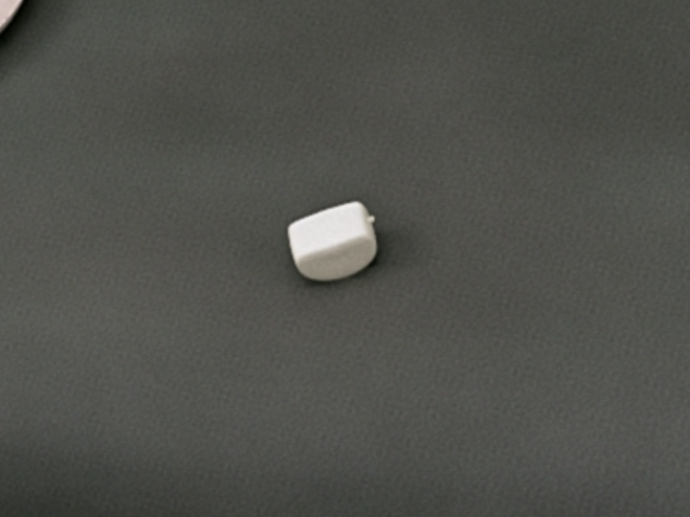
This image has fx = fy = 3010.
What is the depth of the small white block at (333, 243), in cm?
219.6
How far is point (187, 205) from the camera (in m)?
2.301
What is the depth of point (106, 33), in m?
2.440
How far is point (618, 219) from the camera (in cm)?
217.3
